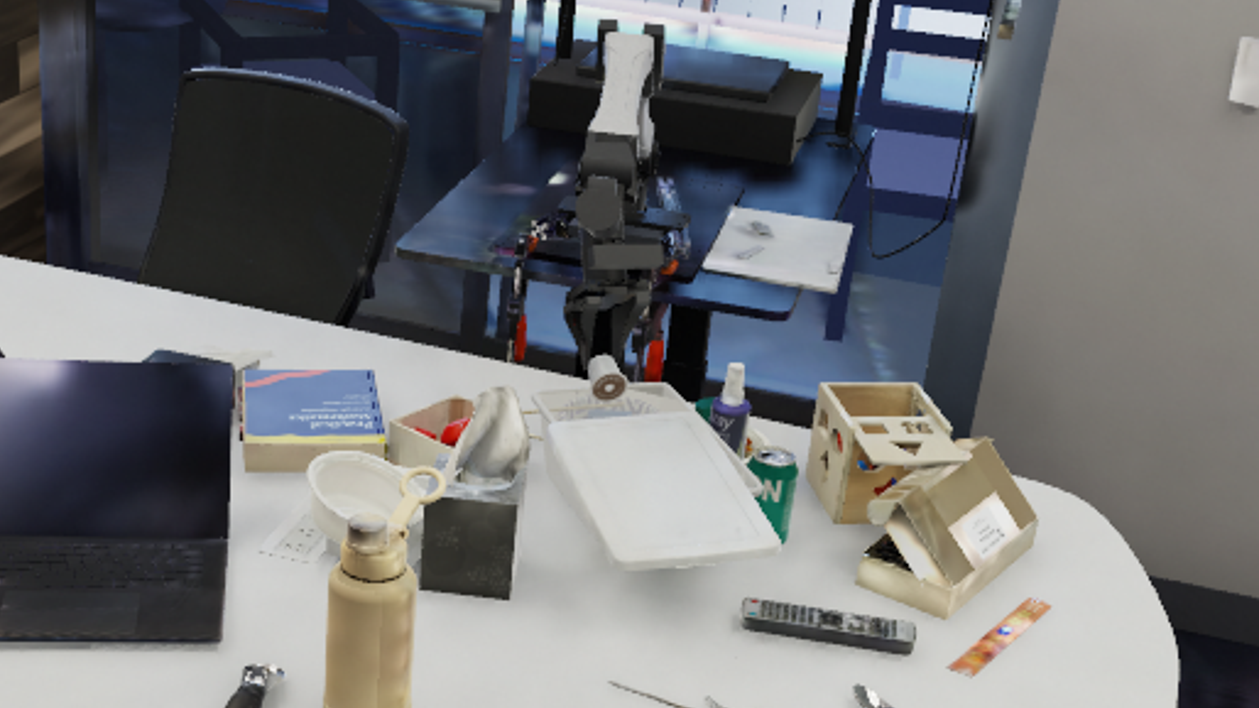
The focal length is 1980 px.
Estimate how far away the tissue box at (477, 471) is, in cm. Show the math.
Physical size ≈ 24.8 cm
Edges: (465, 594), (486, 389)
Size in pixels = √((486 − 465)² + (594 − 389)²) = 206 px
Depth = focal length × physical size ÷ size in pixels = 1980 × 24.8 ÷ 206 = 238.4 cm
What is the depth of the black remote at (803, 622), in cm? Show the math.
Physical size ≈ 20.4 cm
Edges: (739, 612), (915, 640)
Size in pixels = √((915 − 739)² + (640 − 612)²) = 178 px
Depth = focal length × physical size ÷ size in pixels = 1980 × 20.4 ÷ 178 = 226.9 cm
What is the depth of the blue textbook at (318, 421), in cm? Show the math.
Physical size ≈ 18.7 cm
Edges: (240, 421), (381, 421)
Size in pixels = 381 − 240 = 141 px
Depth = focal length × physical size ÷ size in pixels = 1980 × 18.7 ÷ 141 = 262.6 cm
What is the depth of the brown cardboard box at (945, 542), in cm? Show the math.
Physical size ≈ 16.4 cm
Edges: (902, 480), (979, 590)
Size in pixels = √((979 − 902)² + (590 − 480)²) = 134 px
Depth = focal length × physical size ÷ size in pixels = 1980 × 16.4 ÷ 134 = 242.3 cm
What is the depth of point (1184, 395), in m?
3.72
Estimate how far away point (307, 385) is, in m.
2.74
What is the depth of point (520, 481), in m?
2.34
